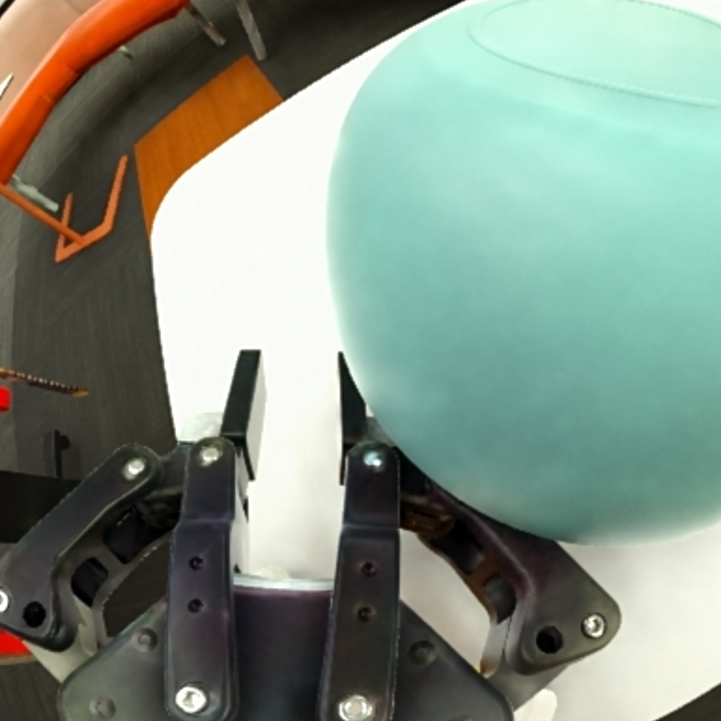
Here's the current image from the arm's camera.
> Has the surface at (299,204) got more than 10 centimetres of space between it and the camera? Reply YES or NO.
YES.
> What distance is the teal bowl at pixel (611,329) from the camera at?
Approximately 4.5 centimetres.
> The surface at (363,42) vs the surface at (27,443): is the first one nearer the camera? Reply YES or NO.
YES.
